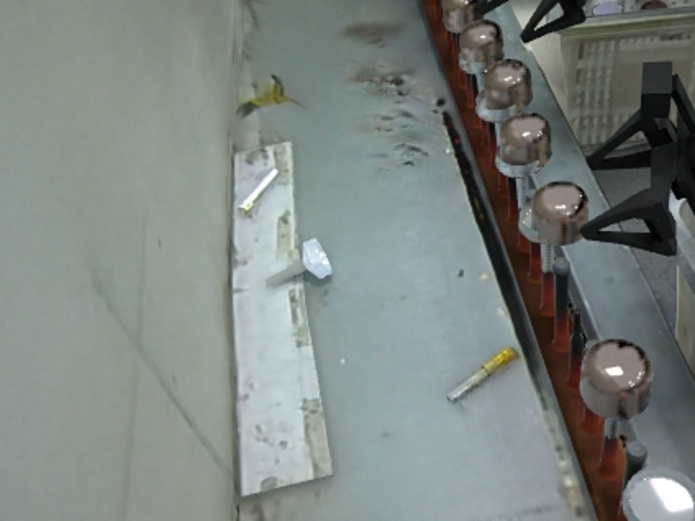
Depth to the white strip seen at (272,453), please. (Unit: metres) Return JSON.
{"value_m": 0.848}
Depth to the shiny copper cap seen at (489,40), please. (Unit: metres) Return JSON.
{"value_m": 0.934}
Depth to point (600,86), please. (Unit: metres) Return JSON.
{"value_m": 1.234}
